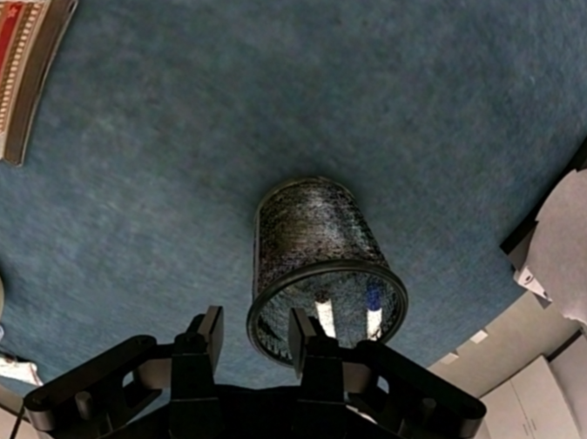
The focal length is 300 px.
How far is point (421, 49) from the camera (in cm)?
14.8
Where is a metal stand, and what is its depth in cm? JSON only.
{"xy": [23, 119], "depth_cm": 17.1}
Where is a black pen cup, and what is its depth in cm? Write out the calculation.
Location: (307, 238)
Opposite edges: (252, 284), (381, 249)
Apparent size = sqrt((381 - 252)**2 + (284 - 249)**2) = 134 px
Real size ~ 7.0 cm
Distance = focal length * real size / apparent size = 300 * 7.0 / 134 = 15.7 cm
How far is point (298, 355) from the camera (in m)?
0.123
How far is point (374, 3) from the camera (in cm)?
13.4
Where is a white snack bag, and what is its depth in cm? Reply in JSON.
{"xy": [5, 368], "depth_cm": 38.3}
